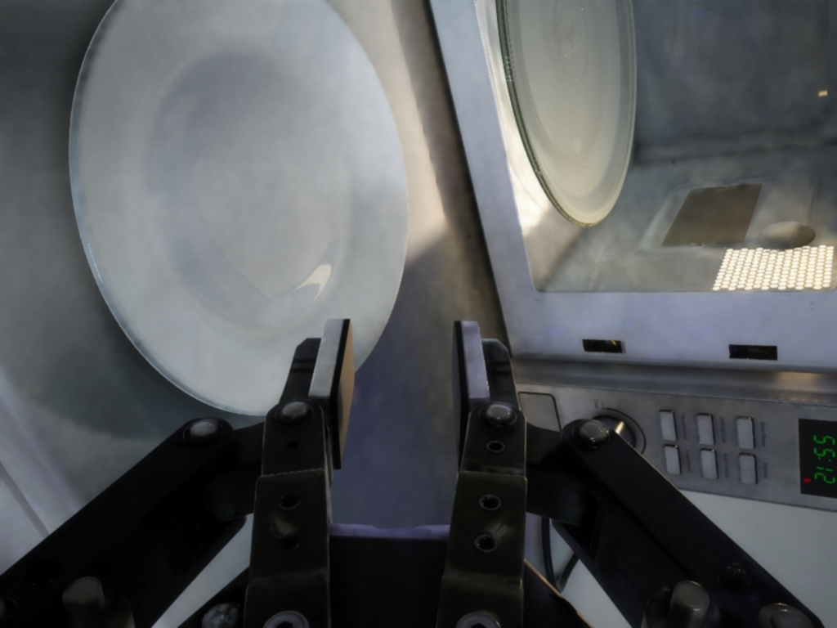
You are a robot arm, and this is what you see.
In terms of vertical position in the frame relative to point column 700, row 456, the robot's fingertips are further up.
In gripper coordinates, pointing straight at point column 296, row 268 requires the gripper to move down.
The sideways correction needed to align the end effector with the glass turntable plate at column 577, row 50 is 0.119 metres right.
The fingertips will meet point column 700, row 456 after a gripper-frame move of 0.179 metres right, 0.186 metres down and 0.168 metres forward.
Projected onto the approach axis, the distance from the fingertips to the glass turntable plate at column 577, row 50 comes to 0.366 metres.
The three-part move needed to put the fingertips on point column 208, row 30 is 0.078 metres left, 0.065 metres up and 0.130 metres forward.
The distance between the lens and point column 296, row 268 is 0.320 metres.
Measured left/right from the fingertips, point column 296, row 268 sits 0.052 metres left.
